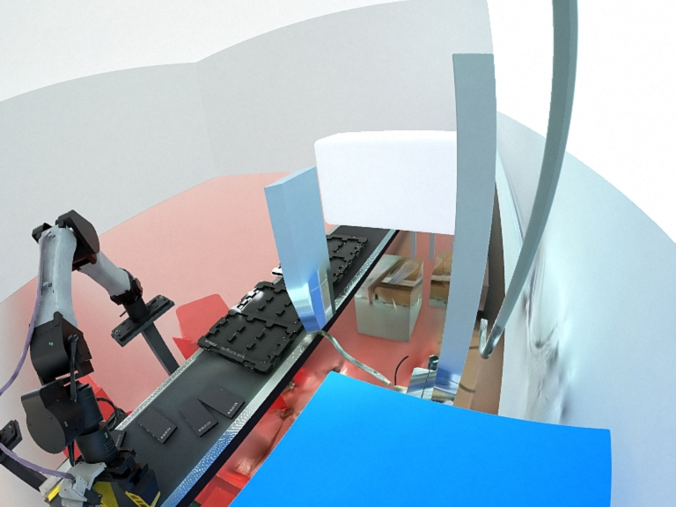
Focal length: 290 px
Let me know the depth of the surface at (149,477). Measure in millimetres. 257 mm
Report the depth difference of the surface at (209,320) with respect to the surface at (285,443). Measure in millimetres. 739 mm
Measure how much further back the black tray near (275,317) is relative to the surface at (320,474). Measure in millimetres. 440 mm
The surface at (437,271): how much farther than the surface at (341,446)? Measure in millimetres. 1471 mm
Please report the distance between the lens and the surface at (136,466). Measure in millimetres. 253 mm
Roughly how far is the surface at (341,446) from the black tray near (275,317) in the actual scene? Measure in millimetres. 443 mm
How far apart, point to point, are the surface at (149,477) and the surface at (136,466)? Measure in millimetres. 23 mm
